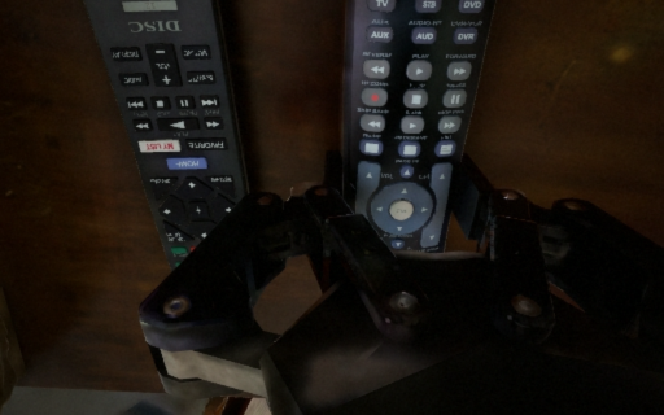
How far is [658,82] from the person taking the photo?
6.53 inches

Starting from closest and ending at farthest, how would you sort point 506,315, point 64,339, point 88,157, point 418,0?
point 506,315, point 418,0, point 88,157, point 64,339

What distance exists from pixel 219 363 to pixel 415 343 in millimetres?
42

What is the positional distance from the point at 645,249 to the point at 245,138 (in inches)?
5.90

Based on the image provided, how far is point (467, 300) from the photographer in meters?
0.088

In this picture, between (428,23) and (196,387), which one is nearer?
(196,387)

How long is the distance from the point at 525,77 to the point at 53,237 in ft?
0.802

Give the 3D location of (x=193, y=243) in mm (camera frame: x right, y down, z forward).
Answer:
(-66, 17, 182)

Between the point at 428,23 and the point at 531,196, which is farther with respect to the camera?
the point at 531,196

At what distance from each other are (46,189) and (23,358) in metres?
0.140

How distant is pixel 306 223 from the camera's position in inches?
4.91

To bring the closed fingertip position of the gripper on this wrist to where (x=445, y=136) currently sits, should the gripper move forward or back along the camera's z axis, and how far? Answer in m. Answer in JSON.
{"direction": "back", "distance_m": 0.031}

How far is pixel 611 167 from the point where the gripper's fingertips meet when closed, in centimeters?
11.0

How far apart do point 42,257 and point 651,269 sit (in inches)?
10.40

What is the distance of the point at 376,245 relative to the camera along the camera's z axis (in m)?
0.096

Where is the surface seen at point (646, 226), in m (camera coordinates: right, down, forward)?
(0.170, 0.010, 0.206)

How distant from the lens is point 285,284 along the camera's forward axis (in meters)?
0.222

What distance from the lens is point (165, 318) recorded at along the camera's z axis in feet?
0.260

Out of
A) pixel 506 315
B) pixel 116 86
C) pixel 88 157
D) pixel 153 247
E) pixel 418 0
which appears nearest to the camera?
pixel 506 315

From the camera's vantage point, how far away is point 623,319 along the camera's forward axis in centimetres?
10.7

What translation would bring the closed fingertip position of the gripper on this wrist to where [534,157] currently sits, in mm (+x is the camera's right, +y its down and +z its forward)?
(70, -7, 9)

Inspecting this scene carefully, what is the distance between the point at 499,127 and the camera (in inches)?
6.89

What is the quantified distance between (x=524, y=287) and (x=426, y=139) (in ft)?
0.240

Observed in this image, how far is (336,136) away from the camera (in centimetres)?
17.5

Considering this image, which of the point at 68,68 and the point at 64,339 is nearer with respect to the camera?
the point at 68,68

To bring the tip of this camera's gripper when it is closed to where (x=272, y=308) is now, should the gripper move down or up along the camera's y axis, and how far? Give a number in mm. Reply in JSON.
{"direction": "down", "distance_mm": 78}

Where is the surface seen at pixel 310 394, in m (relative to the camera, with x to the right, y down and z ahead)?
(-0.004, 0.033, 0.068)
